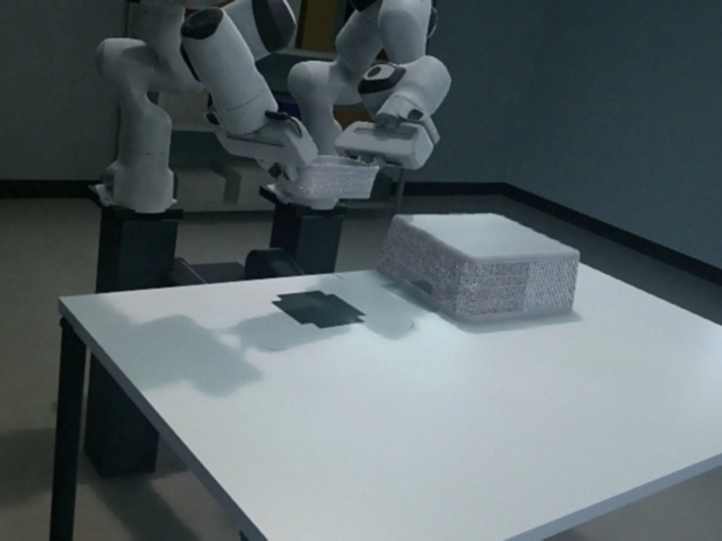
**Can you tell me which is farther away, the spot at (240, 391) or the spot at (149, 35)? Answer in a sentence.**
Between the spot at (149, 35) and the spot at (240, 391), the one that lies farther from the camera is the spot at (149, 35).

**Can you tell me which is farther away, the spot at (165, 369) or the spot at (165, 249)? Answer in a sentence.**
Between the spot at (165, 249) and the spot at (165, 369), the one that lies farther from the camera is the spot at (165, 249).

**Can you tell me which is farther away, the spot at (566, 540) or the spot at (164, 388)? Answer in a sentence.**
Between the spot at (164, 388) and the spot at (566, 540), the one that lies farther from the camera is the spot at (566, 540).

